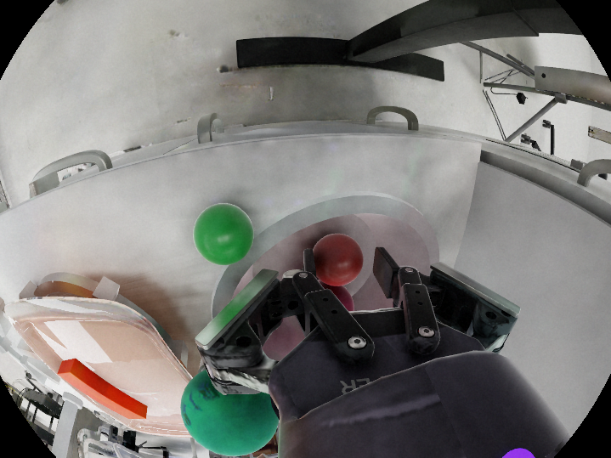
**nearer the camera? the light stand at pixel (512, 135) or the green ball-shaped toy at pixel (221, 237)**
the green ball-shaped toy

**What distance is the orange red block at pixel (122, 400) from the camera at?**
11.7 cm

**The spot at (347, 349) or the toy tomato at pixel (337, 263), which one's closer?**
the spot at (347, 349)

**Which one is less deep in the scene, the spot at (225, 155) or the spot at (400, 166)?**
the spot at (225, 155)

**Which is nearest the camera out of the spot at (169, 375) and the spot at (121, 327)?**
the spot at (121, 327)

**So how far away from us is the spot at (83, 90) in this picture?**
33.1 cm

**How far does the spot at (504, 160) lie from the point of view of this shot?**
11.6 cm

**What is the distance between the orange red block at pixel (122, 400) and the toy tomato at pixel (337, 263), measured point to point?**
22.1 cm

